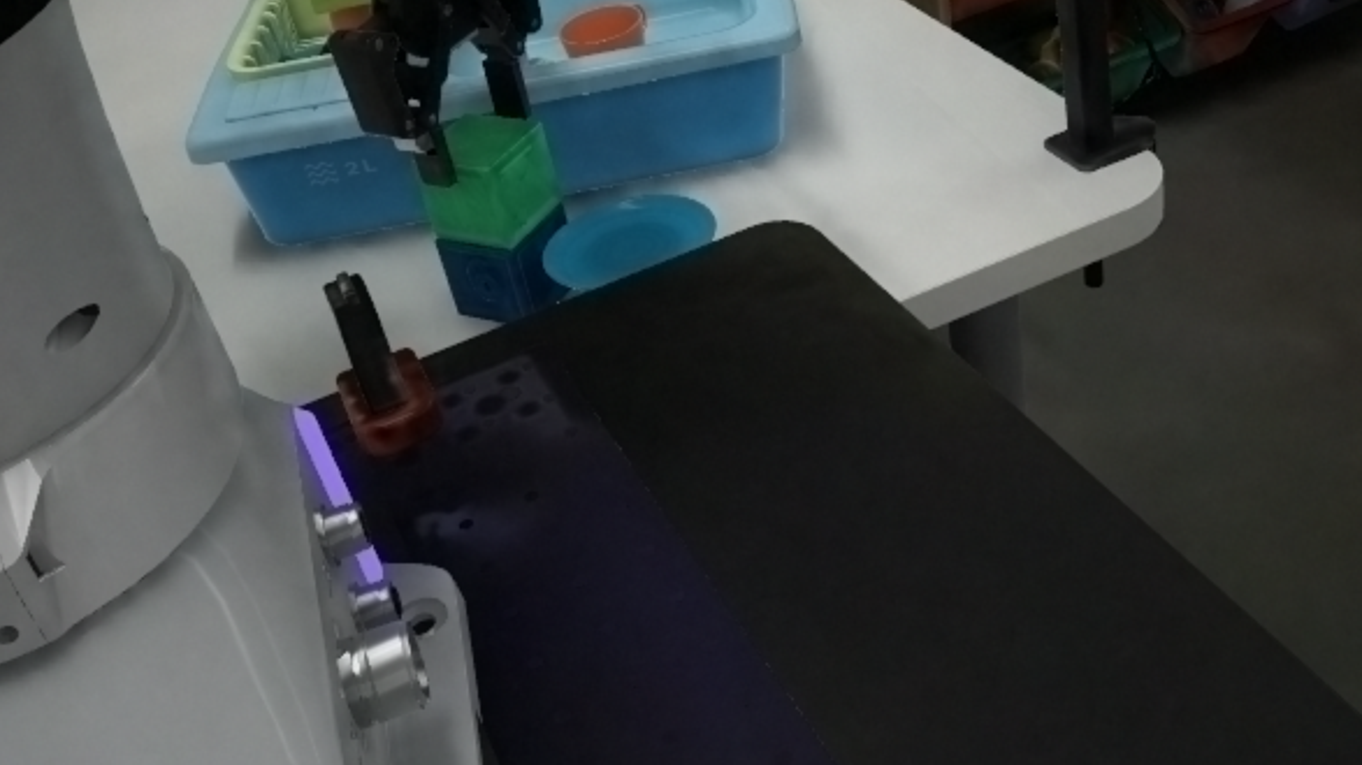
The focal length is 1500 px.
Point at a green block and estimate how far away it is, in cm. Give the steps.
Position in the image: (495, 209)
Edges: (424, 199), (551, 164)
Apparent span = √((551 - 424)² + (199 - 164)²) = 132 px
Actual span ≈ 7.4 cm
Distance from the camera = focal length × actual span / apparent span = 1500 × 7.4 / 132 = 84.1 cm
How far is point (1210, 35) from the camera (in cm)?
207.8
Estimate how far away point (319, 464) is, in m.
0.43
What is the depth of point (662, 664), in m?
0.47
